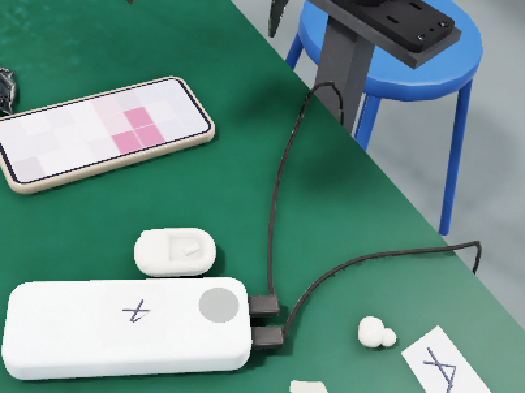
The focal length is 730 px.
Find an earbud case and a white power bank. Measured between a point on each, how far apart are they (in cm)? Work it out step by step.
Earbud case: at (150, 257), depth: about 50.4 cm
White power bank: at (202, 337), depth: about 46.1 cm
Difference across the image: about 6.3 cm
Depth difference = 50.4 - 46.1 = 4.3 cm
Distance = sqrt(difference across the image^2 + depth difference^2) = sqrt(6.3^2 + 4.3^2) = 7.6 cm
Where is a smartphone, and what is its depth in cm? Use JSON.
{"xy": [55, 133], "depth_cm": 58.3}
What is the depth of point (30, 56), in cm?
65.7
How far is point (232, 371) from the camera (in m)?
0.478
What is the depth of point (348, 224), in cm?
57.8
